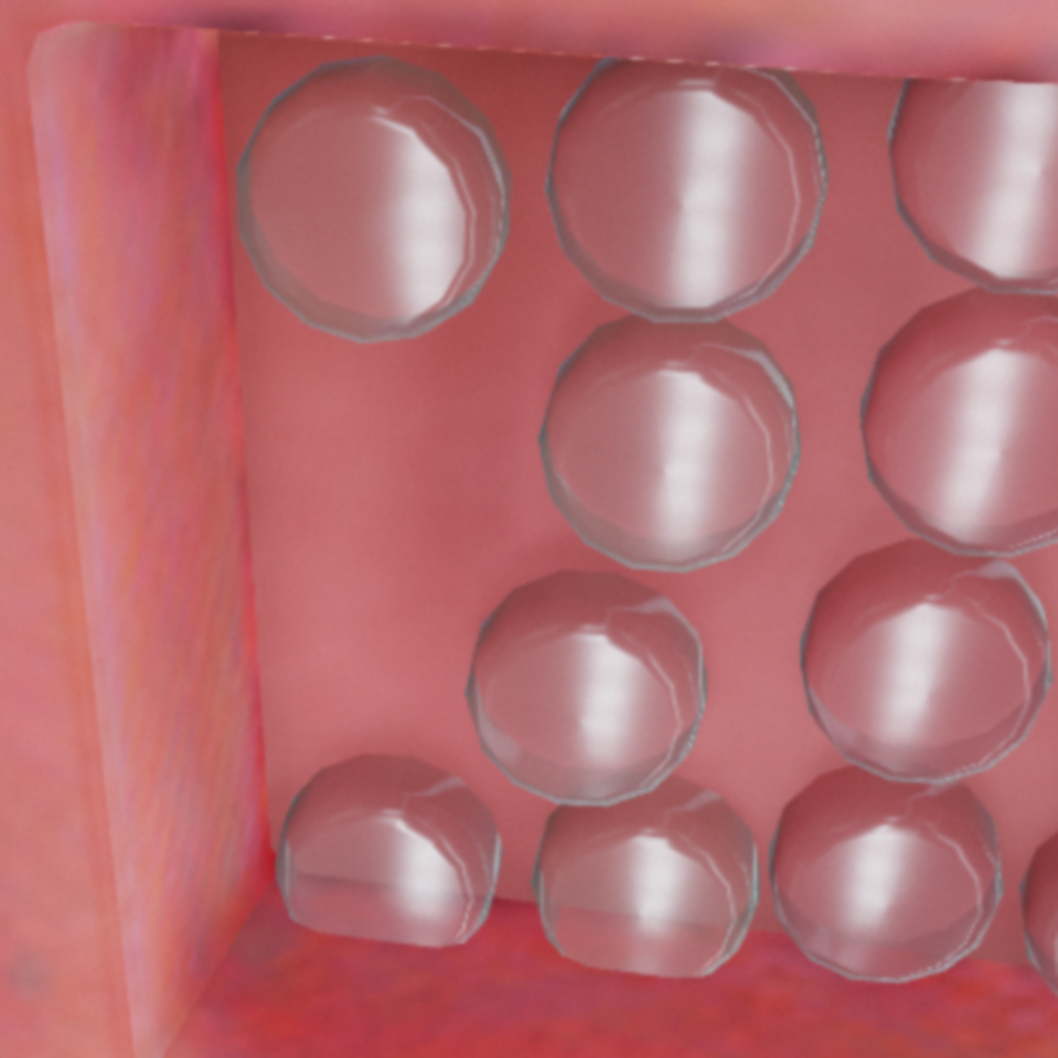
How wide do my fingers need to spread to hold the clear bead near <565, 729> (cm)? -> 1.4cm
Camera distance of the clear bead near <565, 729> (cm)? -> 12.1cm
